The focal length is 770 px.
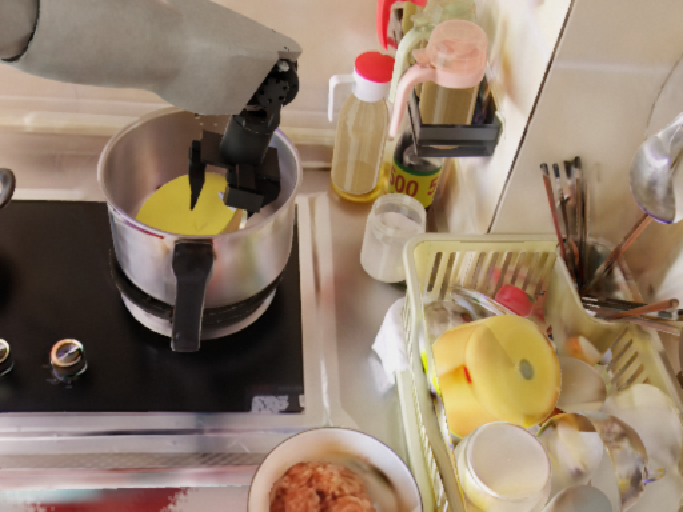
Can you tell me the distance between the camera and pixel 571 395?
3.065 ft

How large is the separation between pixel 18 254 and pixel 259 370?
406mm

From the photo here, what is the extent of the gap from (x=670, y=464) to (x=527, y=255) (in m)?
0.32

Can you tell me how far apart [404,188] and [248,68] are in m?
0.42

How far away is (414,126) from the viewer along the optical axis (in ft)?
3.29

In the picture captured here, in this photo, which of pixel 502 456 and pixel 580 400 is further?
pixel 580 400

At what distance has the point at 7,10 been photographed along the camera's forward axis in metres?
0.62

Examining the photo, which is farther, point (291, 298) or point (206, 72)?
point (291, 298)

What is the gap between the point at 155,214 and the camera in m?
1.08

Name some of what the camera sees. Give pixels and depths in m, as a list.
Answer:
- oil bottle (363, 163): 1.243 m
- green dish rack (578, 338): 0.964 m
- pink-topped condiment jug (443, 92): 0.932 m
- white bowl (367, 460): 0.925 m

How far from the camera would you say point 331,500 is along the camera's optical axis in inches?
35.03

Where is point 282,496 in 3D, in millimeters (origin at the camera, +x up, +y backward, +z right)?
(-281, -892, -69)

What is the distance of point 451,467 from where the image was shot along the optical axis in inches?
30.62

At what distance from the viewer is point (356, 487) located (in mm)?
916

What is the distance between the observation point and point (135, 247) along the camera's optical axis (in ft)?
3.08

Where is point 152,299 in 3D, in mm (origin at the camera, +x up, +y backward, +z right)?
(-59, -1049, -259)

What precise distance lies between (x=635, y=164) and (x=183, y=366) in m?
0.62

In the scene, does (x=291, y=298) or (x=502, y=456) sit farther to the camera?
(x=291, y=298)
